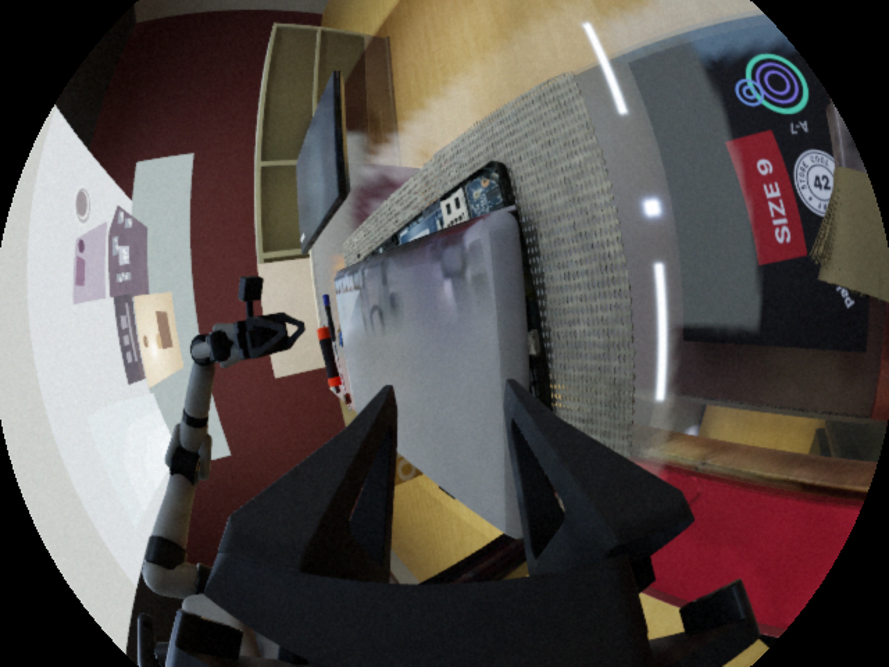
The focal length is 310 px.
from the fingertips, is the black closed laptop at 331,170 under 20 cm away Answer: no
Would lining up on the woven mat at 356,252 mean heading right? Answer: no
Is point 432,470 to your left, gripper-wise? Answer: yes
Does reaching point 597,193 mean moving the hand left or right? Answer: right
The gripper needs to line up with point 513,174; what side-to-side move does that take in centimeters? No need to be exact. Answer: 5 right
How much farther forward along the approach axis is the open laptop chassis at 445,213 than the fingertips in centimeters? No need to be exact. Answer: 15
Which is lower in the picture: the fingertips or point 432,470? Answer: point 432,470
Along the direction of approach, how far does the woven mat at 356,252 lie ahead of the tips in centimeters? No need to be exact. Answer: 35
